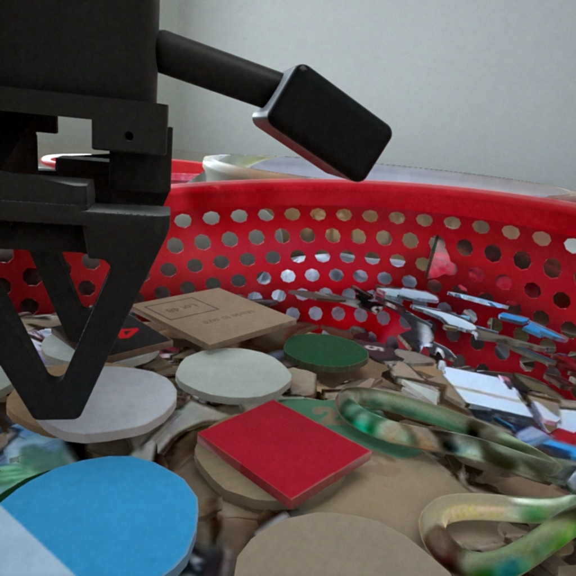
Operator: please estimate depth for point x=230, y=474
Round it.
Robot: ~0.18 m
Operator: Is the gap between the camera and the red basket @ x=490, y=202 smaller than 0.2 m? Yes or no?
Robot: no
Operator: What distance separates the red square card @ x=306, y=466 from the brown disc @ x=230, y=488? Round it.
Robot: ~0.03 m
